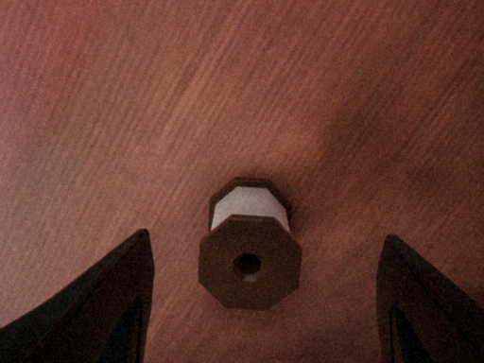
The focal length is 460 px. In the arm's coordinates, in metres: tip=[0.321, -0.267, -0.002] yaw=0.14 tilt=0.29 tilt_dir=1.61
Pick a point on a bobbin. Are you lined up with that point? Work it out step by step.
Bobbin: at (233, 253)
Going straight down, the gripper lands at: (262, 233)
Offset right in the image ~ -0.007 m
Offset up in the image ~ -0.006 m
Image right, in the arm's axes = (cos(yaw), sin(yaw)) = (cos(0.14), sin(0.14)) = (0.990, 0.140)
Image up, in the arm's axes = (-sin(yaw), cos(yaw)) = (-0.140, 0.990)
Move = offset right * image right + offset up * image up = -0.007 * (0.990, 0.140) + (-0.006) * (-0.140, 0.990) = (-0.006, -0.007) m
New position = tip + move = (0.321, -0.267) + (-0.006, -0.007) = (0.315, -0.274) m
Length of the move = sqrt((-0.006)**2 + (-0.007)**2) = 0.009 m
Lined up (within 0.02 m)? 0.009 < 0.02, so yes
